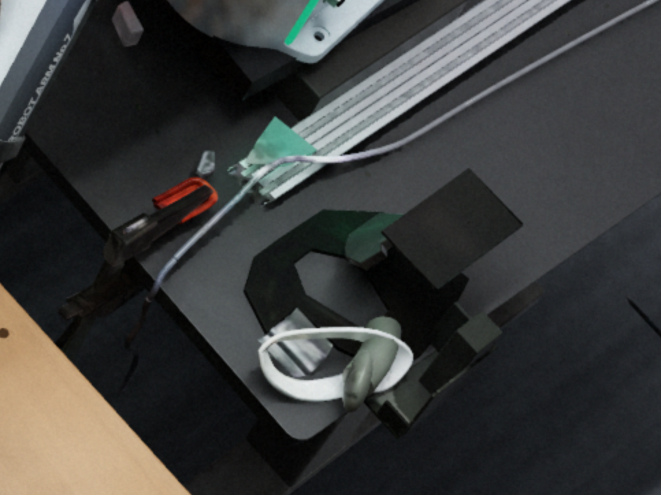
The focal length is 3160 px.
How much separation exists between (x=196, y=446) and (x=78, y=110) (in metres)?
0.931

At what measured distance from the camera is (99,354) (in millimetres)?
3289

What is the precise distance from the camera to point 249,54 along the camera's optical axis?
2.397m

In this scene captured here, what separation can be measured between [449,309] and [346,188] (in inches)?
5.77

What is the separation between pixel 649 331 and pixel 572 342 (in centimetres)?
10.0

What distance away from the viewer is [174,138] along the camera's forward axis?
241.3 cm

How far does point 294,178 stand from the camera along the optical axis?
2.410 m

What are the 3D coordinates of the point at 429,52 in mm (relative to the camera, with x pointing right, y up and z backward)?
(79, 156, -2522)

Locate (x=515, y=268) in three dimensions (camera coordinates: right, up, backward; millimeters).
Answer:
(144, -17, -2460)

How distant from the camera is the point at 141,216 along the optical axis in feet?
7.590

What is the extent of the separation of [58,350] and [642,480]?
51.27 inches

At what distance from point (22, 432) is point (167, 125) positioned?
31.0cm

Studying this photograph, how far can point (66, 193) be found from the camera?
2.373 meters

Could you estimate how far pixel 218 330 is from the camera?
92.13 inches

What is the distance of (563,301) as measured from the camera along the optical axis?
3524 mm

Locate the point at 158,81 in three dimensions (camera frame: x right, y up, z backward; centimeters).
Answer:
(-13.2, 12.8, -243.5)

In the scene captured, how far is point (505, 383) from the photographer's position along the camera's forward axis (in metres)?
3.442
